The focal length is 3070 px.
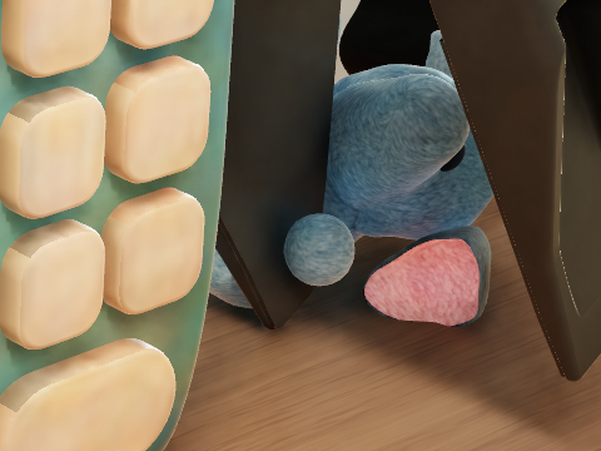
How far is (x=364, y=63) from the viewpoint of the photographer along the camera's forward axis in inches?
25.01

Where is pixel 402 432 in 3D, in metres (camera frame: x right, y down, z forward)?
(0.017, 0.035, 0.517)

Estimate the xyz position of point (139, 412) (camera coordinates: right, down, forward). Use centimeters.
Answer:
(-2.5, 2.9, 47.6)

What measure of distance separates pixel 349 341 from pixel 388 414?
0.027m

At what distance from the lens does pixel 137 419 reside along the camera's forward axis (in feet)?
1.562

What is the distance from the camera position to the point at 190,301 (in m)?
0.483

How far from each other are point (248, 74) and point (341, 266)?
0.123 ft

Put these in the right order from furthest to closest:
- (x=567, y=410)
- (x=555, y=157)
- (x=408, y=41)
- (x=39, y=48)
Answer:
(x=408, y=41) → (x=567, y=410) → (x=555, y=157) → (x=39, y=48)

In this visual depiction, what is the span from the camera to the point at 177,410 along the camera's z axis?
19.29 inches

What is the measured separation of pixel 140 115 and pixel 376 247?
135 millimetres

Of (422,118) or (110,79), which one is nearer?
(110,79)

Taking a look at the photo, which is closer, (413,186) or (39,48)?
(39,48)

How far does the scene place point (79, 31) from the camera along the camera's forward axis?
43.8 centimetres

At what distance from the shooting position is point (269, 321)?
0.545 m

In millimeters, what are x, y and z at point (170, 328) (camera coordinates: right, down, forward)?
(-20, 16, 482)

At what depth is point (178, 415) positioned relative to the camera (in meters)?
0.491

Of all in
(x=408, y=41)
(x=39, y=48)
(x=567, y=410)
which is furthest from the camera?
(x=408, y=41)

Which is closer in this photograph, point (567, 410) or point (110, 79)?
point (110, 79)

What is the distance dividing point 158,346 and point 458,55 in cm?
6.6

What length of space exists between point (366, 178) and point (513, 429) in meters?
0.057

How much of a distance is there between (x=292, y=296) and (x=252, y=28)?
0.161 ft

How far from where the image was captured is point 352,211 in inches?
22.03

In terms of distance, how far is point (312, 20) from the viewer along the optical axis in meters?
0.547
